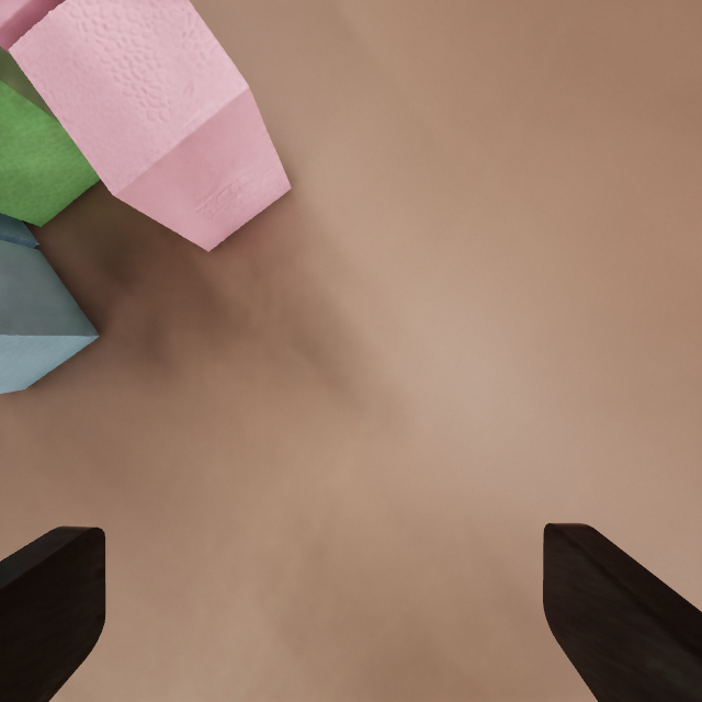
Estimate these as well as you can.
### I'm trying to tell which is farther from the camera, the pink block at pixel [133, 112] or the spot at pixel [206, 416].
I'd go with the spot at pixel [206, 416].

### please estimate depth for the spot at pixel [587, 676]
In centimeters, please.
Depth: 4.4 cm.

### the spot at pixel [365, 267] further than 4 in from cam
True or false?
True.

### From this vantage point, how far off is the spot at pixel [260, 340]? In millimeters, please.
I'd say 158 mm.

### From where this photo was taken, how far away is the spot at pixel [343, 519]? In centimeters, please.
Around 16.3 cm.

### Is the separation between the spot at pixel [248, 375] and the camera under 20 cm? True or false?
True.

